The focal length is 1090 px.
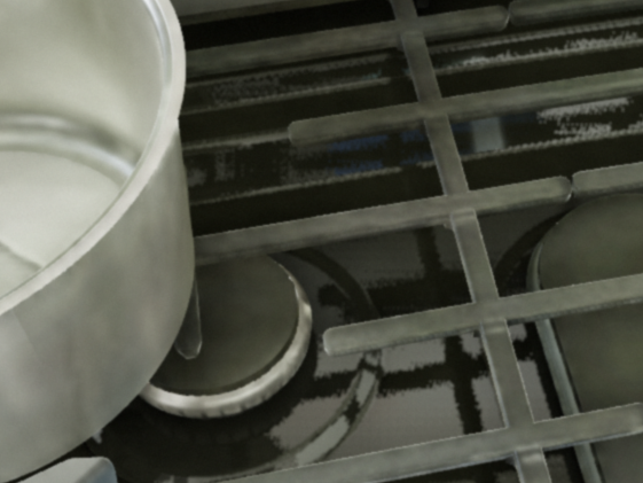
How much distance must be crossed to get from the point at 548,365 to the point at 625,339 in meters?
0.036

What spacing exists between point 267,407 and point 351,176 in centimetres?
12.8

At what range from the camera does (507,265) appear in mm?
462

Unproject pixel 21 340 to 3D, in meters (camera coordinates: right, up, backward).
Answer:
(-0.078, -0.026, -0.293)

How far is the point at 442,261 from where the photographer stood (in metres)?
0.470

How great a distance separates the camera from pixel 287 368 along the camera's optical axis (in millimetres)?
422

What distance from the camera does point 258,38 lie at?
524 mm

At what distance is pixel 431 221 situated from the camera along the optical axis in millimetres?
411

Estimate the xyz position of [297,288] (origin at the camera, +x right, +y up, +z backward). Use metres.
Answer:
(-0.010, -0.019, -0.443)

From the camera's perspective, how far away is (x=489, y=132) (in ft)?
1.654

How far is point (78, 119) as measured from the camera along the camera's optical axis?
43.4cm

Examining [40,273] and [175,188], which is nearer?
[40,273]

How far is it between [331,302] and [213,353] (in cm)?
6.2

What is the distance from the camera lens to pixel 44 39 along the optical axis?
41.0 centimetres

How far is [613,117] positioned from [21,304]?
0.316 meters

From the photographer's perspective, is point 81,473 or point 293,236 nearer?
point 81,473

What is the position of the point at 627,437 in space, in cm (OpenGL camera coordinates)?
(10.9, -7.0, -37.8)

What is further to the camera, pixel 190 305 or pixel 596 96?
pixel 596 96

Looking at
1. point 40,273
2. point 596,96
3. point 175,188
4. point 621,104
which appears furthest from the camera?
point 621,104

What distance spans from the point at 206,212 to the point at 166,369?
0.343ft

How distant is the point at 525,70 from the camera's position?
51.0 centimetres

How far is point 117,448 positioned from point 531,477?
169 millimetres

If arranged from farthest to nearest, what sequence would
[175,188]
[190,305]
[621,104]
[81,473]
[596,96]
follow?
[621,104]
[596,96]
[190,305]
[175,188]
[81,473]
